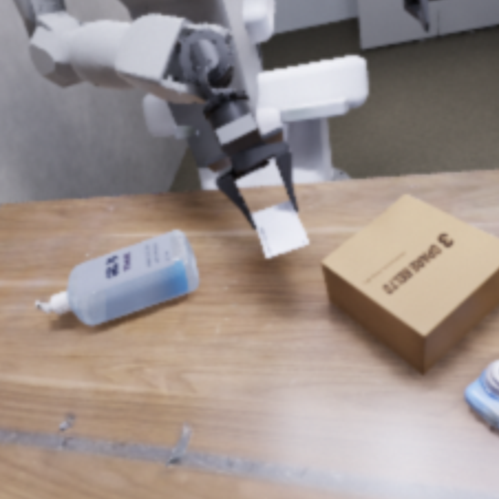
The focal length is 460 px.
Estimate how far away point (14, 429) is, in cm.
63.2
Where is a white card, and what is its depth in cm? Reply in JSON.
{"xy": [274, 237], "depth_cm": 56.8}
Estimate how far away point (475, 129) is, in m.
2.006
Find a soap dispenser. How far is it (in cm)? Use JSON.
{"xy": [113, 296], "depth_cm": 66.2}
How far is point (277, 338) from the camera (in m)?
0.608
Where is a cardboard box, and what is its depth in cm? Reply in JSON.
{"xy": [402, 281], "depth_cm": 50.9}
